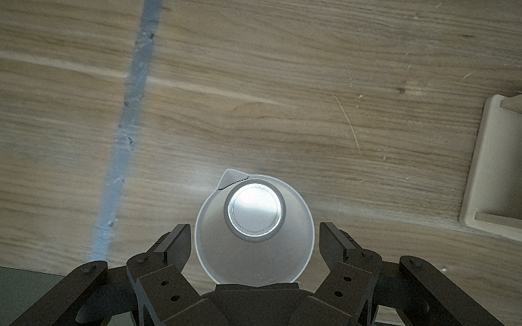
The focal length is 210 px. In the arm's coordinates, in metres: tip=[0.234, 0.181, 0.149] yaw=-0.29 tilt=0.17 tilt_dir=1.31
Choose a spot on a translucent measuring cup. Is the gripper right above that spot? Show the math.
Translucent measuring cup: pixel (245, 216)
Spot straight below the gripper: (255, 212)
Gap right in the image ≈ -0.011 m
Gap up in the image ≈ -0.004 m
Image right, in the arm's axes = (cos(yaw), sin(yaw)) = (cos(-0.29), sin(-0.29)) = (0.958, -0.286)
Image up, in the arm's axes = (-sin(yaw), cos(yaw)) = (0.286, 0.958)
Move = gap right × image right + gap up × image up = -0.011 × (0.958, -0.286) + (-0.004) × (0.286, 0.958) = (-0.012, -0.001) m
Target = tip + move = (0.234, 0.181) + (-0.012, -0.001) = (0.222, 0.180) m
Length of the move = √((-0.012)² + (-0.001)²) = 0.012 m
Lined up (within 0.02 m)? 0.012 < 0.02, so yes
